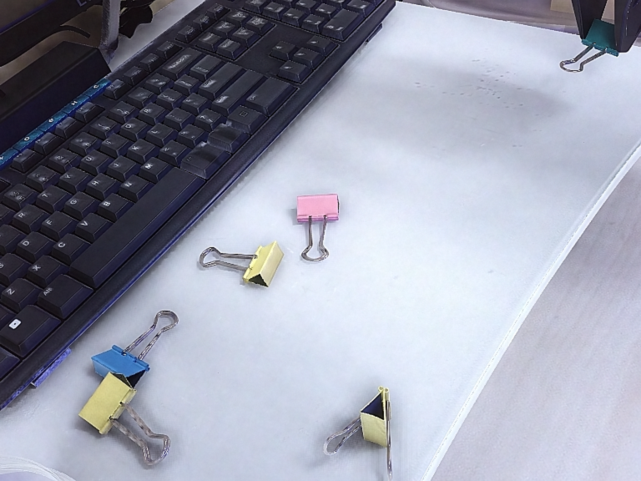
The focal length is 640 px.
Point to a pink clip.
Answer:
(308,208)

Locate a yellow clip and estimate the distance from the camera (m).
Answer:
[118,387], 0.314 m

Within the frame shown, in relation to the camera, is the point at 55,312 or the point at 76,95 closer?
the point at 55,312

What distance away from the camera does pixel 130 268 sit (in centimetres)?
37.0

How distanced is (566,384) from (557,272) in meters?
0.085

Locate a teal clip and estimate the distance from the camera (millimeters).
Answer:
(603, 37), 417 millimeters

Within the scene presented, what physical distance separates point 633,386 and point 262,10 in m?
0.397

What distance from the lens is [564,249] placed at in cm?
36.3

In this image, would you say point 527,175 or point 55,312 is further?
point 527,175

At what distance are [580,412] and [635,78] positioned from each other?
249 mm

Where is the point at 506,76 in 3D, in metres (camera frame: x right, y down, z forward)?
(0.139, -0.123, 0.481)

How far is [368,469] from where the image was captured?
288 millimetres

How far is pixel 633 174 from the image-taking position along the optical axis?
47.8 centimetres

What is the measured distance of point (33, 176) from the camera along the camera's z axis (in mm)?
412

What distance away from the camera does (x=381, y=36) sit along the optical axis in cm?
54.3

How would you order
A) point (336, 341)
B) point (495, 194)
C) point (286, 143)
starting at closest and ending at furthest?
point (336, 341) → point (495, 194) → point (286, 143)

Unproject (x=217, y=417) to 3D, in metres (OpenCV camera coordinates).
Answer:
(-0.050, 0.087, 0.315)

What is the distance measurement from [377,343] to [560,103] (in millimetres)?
235

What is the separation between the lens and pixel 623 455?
336mm

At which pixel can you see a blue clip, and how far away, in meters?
(131, 371), 0.330 meters

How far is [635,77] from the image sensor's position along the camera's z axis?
46.1 cm
